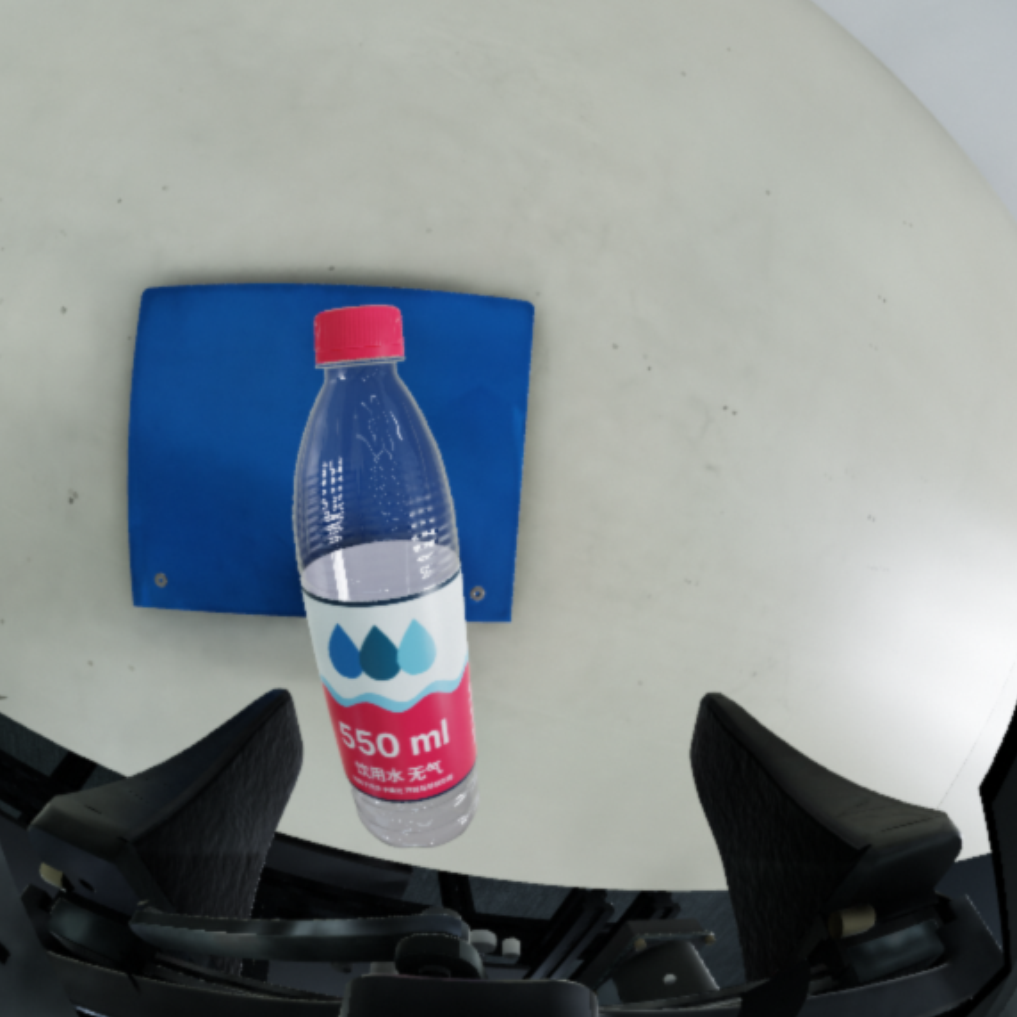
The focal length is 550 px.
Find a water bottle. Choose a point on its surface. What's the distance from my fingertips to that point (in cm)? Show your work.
Where the fingertips would meet: pixel (496, 728), depth ≈ 12.7 cm
Water bottle: pixel (412, 636), depth ≈ 18.5 cm
Ahead = object depth − fingertip depth = 18.5 − 12.7 = 5.8 cm
Right of the fingertips ≈ -3.1 cm
Down from the fingertips ≈ -1.2 cm
Total distance = √(ahead² + right² + down²) = √(5.8² + (-3.1)² + (-1.2)²) = 6.7 cm
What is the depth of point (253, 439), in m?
0.221
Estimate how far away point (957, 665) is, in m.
0.393
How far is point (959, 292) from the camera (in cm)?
30.5
